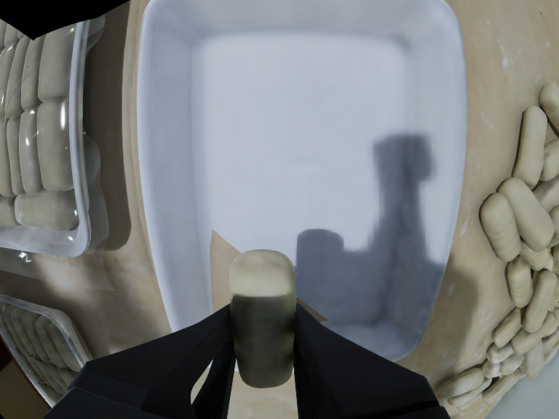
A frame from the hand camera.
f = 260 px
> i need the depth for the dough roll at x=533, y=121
11.8 cm
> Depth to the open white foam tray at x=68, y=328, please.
15.7 cm
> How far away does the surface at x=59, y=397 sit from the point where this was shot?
17.8 cm
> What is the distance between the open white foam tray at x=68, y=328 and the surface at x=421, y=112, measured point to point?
31.5 cm
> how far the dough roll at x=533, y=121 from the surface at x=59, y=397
57.0 cm
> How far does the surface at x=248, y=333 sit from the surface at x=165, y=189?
8.5 cm
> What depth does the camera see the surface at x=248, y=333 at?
8.5 cm
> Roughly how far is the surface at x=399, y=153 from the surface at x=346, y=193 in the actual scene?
4.0 cm
